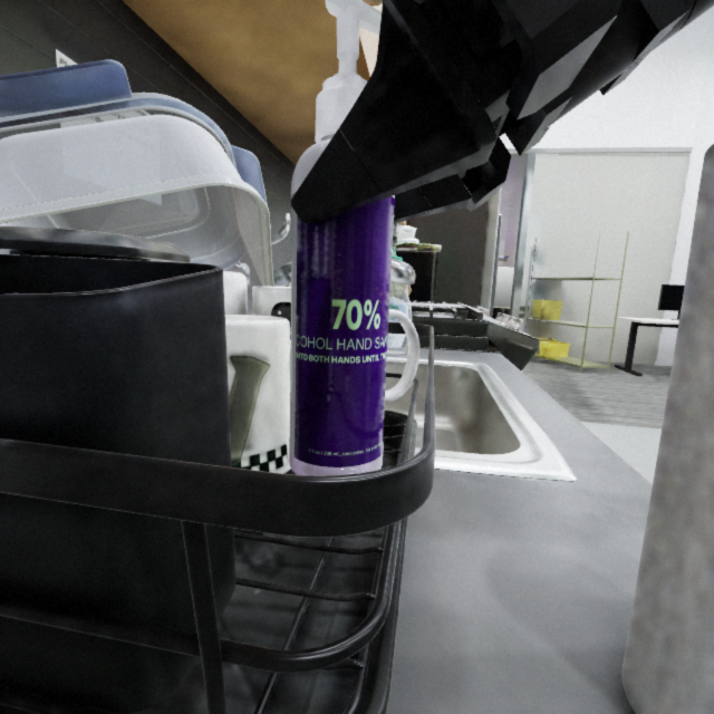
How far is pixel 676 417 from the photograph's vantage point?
142 mm

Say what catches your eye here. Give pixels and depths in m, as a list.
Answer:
- white mug (409, 373): 0.331 m
- black dish rack (355, 498): 0.063 m

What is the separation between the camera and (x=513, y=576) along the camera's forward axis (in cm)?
22.9

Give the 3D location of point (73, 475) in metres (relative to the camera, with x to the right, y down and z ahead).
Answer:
(-0.047, 0.020, 0.069)

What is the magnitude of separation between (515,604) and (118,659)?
0.184 m

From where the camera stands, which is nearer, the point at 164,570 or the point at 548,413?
the point at 164,570

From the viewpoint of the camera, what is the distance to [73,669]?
0.101m

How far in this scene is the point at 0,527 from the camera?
0.087 m

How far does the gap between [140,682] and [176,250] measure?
197 mm

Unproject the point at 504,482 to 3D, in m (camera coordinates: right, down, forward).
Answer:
(0.122, 0.103, 0.341)

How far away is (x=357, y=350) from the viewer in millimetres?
182

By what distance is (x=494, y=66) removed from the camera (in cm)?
12.0

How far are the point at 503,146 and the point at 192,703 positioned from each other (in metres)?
0.276

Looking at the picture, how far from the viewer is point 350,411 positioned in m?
0.185

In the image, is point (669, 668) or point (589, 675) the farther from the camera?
point (589, 675)

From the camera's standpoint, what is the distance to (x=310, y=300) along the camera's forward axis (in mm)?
179

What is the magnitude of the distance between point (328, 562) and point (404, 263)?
0.451 m

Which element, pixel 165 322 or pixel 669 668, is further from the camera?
pixel 669 668
